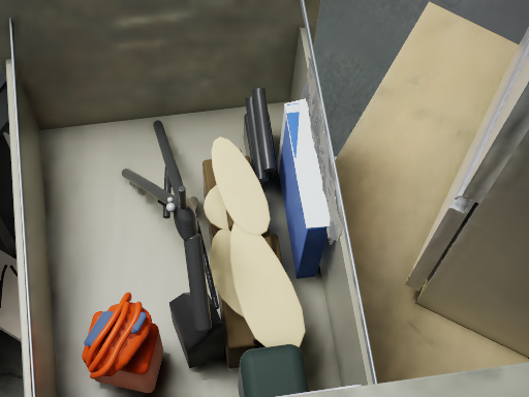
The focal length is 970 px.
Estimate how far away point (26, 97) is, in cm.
111.9
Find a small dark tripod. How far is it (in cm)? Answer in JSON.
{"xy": [188, 234], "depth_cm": 92.4}
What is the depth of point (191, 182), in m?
1.184
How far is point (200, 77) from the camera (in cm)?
114.2
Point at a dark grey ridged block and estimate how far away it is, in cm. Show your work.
Position in the image: (260, 130)
Edges: (251, 97), (265, 181)
Span in pixels = √((265 − 251)² + (181 − 97)²) = 85 px
Real span ≈ 9.9 cm
Depth = focal length × real span ÷ span in pixels = 970 × 9.9 ÷ 85 = 113.0 cm
